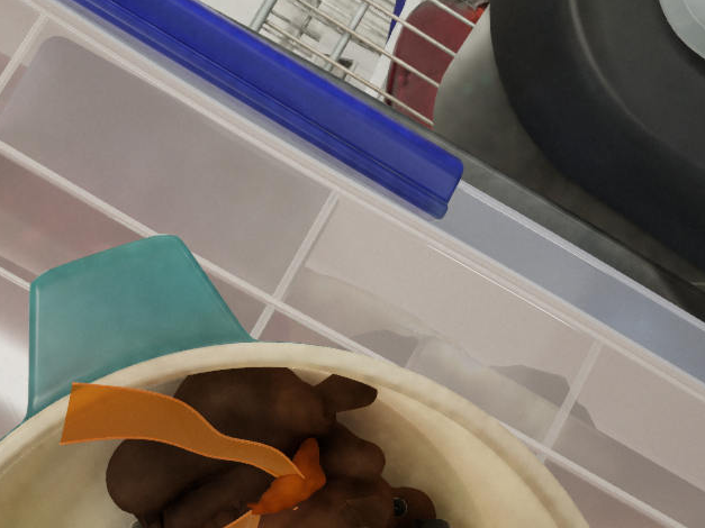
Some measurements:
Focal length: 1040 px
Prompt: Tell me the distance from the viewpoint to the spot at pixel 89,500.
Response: 20.7 centimeters

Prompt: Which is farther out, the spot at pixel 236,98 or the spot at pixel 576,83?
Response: The spot at pixel 576,83

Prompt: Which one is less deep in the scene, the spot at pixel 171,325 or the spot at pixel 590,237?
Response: The spot at pixel 171,325

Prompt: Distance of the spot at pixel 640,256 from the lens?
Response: 31.6 centimeters

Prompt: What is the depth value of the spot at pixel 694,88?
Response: 29.3 centimeters

